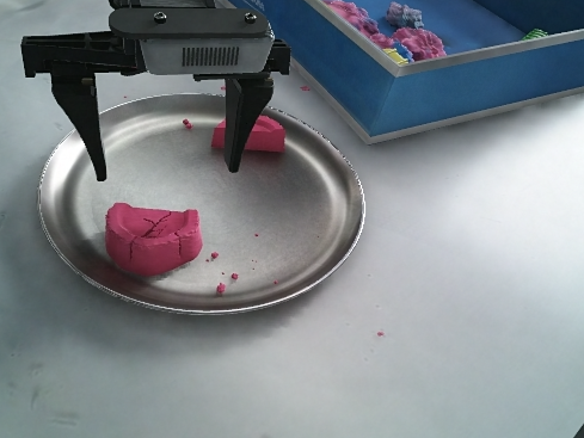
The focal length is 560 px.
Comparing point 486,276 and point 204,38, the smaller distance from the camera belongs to point 204,38.
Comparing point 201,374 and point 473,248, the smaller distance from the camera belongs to point 201,374.
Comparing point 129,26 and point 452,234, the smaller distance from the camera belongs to point 129,26.
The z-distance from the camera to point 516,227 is 503 mm.
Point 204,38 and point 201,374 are 207 mm apart.
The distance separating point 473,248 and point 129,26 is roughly 334 mm.
